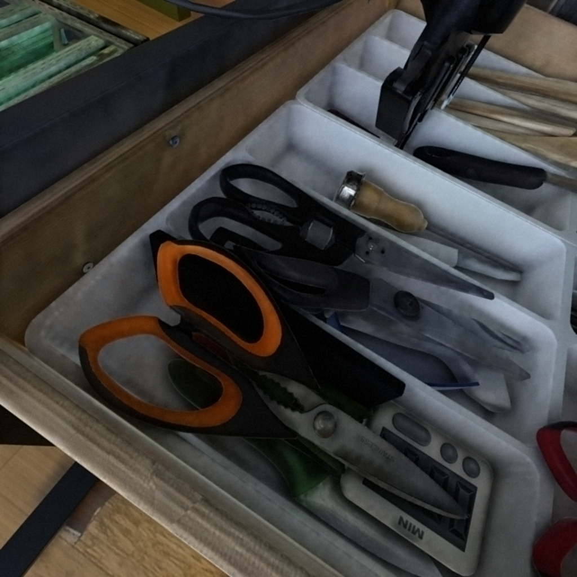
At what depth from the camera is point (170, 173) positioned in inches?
8.16

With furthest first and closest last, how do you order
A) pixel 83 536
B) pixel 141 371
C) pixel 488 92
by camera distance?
pixel 83 536 > pixel 488 92 > pixel 141 371

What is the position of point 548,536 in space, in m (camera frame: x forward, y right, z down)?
(0.148, 0.124, 0.119)

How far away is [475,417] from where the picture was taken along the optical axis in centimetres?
17.6

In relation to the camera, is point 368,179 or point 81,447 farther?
point 368,179

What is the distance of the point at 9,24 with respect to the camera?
29.5cm

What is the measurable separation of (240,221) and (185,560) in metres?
0.870

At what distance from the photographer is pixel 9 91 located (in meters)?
0.248

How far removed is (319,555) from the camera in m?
0.136

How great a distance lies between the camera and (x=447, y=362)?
23.1cm

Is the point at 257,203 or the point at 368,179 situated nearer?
the point at 257,203

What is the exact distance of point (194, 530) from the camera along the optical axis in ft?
0.323

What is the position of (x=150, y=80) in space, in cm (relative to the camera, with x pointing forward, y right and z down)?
(17.1, -7.6, -11.4)

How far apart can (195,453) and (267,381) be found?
0.202 ft

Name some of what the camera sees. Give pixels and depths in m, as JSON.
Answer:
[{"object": "thin wooden utensil", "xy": [474, 75], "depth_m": 0.396}, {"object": "grey handled scissors", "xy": [416, 312], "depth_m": 0.196}, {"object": "black handled utensil", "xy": [444, 160], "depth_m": 0.325}, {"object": "black handled scissors", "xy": [238, 200], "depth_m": 0.216}]

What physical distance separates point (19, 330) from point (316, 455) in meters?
0.184

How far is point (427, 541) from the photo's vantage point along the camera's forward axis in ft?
0.548

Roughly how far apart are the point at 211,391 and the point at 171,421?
45 mm
